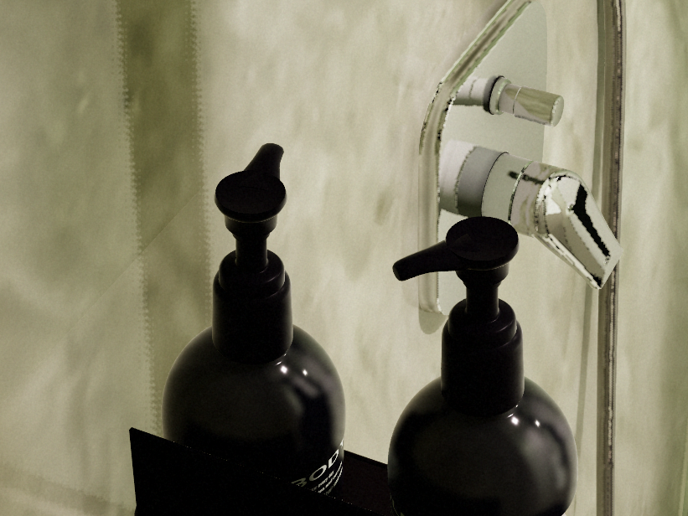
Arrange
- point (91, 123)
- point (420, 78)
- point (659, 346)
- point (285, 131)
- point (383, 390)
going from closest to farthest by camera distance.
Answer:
point (91, 123) < point (285, 131) < point (420, 78) < point (383, 390) < point (659, 346)

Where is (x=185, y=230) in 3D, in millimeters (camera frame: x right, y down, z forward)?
(-72, -12, 1056)

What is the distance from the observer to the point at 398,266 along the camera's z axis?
75.8 cm

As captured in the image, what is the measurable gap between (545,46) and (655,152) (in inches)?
14.44

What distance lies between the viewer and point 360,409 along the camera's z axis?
132.9 centimetres

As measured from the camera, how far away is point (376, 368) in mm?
1334

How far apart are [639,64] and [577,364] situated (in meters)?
0.23

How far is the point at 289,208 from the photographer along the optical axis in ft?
3.79

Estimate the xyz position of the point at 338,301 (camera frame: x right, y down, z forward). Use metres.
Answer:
(-0.003, 0.024, 1.251)

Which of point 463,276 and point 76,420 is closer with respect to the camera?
point 463,276

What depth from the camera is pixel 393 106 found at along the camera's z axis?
1245 millimetres

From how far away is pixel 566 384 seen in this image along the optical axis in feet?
5.62

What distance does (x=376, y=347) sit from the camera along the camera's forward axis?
4.345ft

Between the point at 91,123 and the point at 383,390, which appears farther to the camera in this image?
the point at 383,390

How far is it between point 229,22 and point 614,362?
0.74 metres

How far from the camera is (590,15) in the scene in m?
1.52
